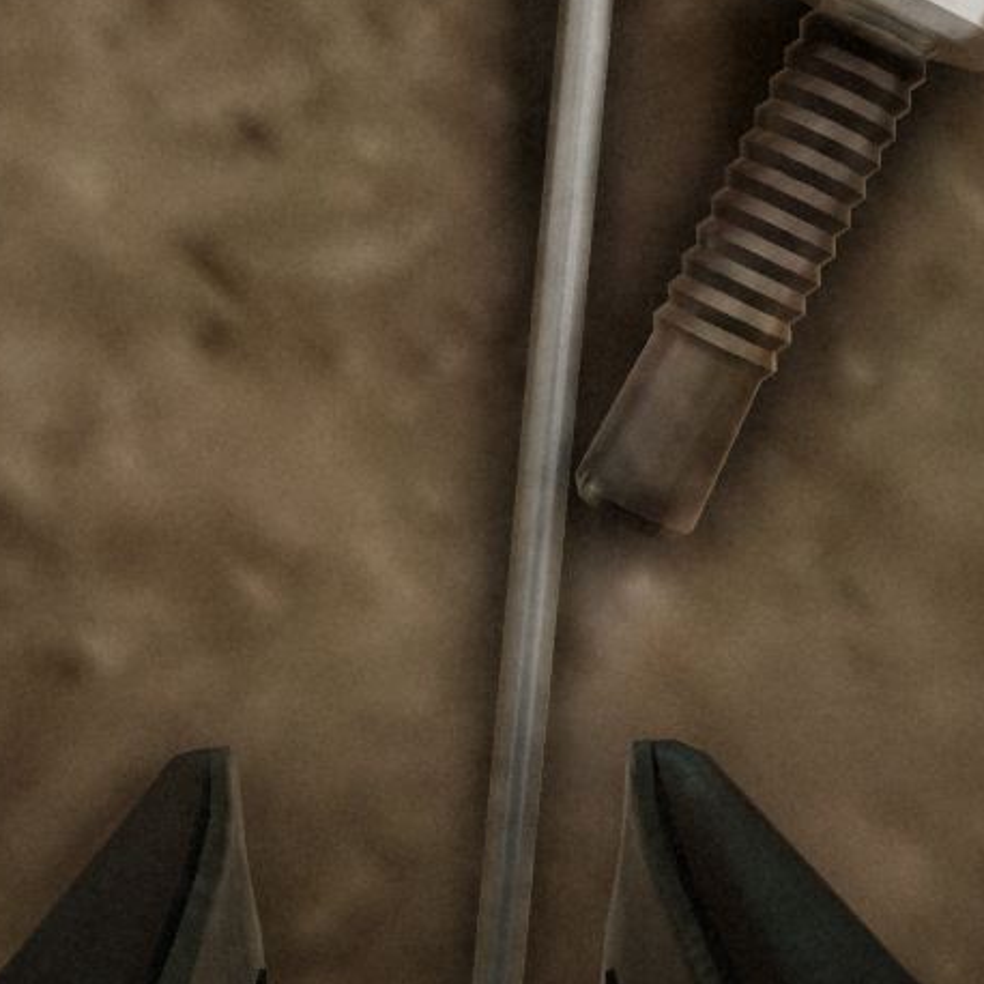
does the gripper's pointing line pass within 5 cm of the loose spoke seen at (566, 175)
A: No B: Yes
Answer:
B
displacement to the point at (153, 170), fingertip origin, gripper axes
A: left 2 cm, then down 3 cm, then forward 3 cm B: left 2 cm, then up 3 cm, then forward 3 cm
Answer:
B
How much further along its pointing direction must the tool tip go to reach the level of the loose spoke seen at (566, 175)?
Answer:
2 cm
